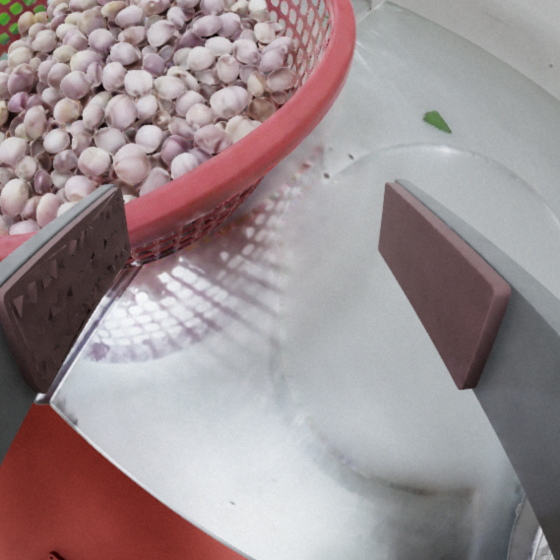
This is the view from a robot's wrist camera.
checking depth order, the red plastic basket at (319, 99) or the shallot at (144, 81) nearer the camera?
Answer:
The red plastic basket
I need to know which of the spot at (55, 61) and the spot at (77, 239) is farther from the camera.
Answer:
The spot at (55, 61)
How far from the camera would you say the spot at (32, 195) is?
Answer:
24.7 cm
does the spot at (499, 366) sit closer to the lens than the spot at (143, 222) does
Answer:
Yes
